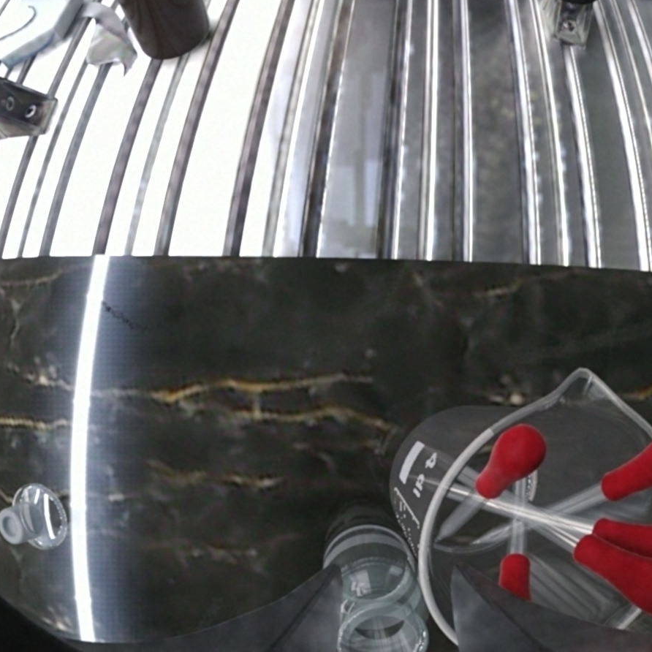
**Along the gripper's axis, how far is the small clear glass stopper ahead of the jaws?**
1.9 inches in the pointing direction.

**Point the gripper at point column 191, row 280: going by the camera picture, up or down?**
Looks like up.

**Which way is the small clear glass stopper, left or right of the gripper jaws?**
For the small clear glass stopper, it's left.

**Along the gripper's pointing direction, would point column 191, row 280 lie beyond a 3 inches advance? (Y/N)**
Y.

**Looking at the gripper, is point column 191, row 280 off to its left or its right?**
Should be left.

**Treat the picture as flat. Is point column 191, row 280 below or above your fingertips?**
In the picture, point column 191, row 280 is above the fingertips.

